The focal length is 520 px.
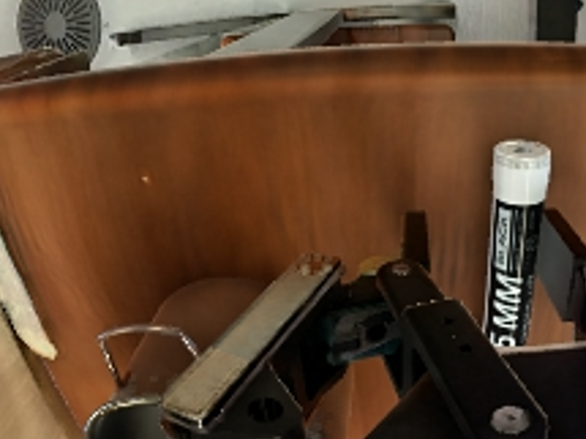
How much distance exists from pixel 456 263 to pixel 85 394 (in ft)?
0.678

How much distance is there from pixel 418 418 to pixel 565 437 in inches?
0.97

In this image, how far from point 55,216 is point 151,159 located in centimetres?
5.7

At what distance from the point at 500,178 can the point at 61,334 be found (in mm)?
213

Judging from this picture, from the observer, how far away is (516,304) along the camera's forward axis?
16.4cm

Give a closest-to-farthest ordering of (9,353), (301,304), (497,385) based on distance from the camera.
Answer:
(497,385) → (301,304) → (9,353)

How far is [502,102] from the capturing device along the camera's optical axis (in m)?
0.149

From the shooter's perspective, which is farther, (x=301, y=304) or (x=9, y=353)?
(x=9, y=353)

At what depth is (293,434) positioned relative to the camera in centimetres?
7.9

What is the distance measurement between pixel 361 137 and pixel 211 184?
0.184 feet

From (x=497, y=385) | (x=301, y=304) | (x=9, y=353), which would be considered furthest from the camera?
(x=9, y=353)

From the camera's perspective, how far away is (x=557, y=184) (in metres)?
0.158

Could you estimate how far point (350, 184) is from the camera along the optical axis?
0.173m

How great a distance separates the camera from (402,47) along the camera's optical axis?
157 mm

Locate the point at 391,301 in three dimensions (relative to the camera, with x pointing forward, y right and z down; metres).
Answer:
(0.112, 0.021, 0.018)

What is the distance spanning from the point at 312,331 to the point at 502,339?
88mm

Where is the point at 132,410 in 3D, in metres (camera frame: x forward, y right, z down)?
(0.200, -0.069, 0.079)

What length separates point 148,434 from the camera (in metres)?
0.206

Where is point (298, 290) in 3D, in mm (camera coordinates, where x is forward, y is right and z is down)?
(110, 1, 15)

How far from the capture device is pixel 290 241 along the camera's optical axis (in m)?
0.187

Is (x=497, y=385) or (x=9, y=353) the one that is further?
(x=9, y=353)

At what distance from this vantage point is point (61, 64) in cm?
28.9
